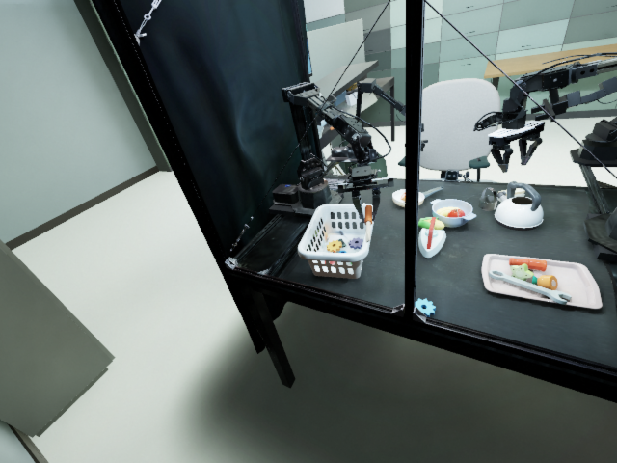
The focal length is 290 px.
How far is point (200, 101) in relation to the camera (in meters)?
0.80

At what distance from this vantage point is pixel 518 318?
0.66 meters

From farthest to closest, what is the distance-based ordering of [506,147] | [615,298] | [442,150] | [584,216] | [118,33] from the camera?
1. [442,150]
2. [584,216]
3. [506,147]
4. [615,298]
5. [118,33]

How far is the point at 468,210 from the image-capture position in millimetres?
974

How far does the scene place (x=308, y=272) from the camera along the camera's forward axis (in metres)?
0.91

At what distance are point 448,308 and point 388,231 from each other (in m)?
0.35

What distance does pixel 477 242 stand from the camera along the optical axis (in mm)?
888

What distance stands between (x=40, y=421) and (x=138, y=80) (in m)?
1.74

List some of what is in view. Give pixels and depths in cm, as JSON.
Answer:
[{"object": "domed kitchenware", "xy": [515, 212], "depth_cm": 88.6}, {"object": "pot", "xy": [464, 220], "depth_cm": 92.4}, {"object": "grey toy wrench", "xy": [539, 289], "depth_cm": 69.2}, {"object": "pale rectangular slab", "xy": [570, 281], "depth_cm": 71.8}, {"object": "white basket", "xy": [349, 271], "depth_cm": 87.5}]

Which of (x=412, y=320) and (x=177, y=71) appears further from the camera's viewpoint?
(x=177, y=71)

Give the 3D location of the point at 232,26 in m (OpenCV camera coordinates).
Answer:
(-0.237, -0.635, 0.886)

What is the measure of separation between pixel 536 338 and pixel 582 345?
0.07 metres

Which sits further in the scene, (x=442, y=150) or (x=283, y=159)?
(x=442, y=150)

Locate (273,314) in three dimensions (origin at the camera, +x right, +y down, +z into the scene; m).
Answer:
(-0.174, 0.407, 1.394)

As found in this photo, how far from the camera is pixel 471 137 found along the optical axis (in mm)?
1630

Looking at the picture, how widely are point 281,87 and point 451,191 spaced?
787 millimetres

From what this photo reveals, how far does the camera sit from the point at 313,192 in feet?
3.63

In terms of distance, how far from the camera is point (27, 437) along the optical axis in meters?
1.38
